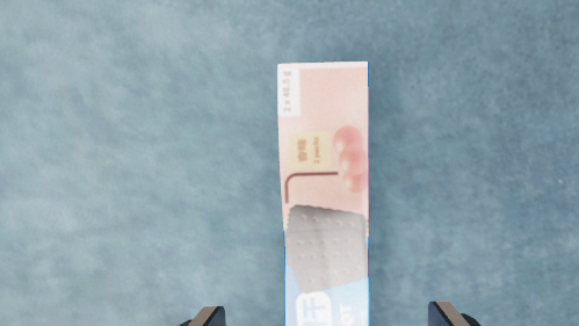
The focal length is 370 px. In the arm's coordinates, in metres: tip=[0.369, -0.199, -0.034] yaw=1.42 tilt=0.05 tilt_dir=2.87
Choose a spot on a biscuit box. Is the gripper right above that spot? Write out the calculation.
Biscuit box: at (312, 140)
Spot straight below the gripper: (326, 279)
Error right in the picture ≈ -0.006 m
Error up in the picture ≈ 0.078 m
Picture right, in the arm's axes = (cos(yaw), sin(yaw)) = (cos(1.42), sin(1.42)) = (0.150, 0.989)
Picture up, in the arm's axes = (-sin(yaw), cos(yaw)) = (-0.989, 0.150)
Move = error right · picture right + error up · picture up = -0.006 · (0.150, 0.989) + 0.078 · (-0.989, 0.150) = (-0.078, 0.006) m
New position = tip + move = (0.369, -0.199) + (-0.078, 0.006) = (0.291, -0.193) m
Distance to move = √((-0.078)² + 0.006²) = 0.078 m
Lined up (within 0.02 m)? 0.078 ≥ 0.02, so no
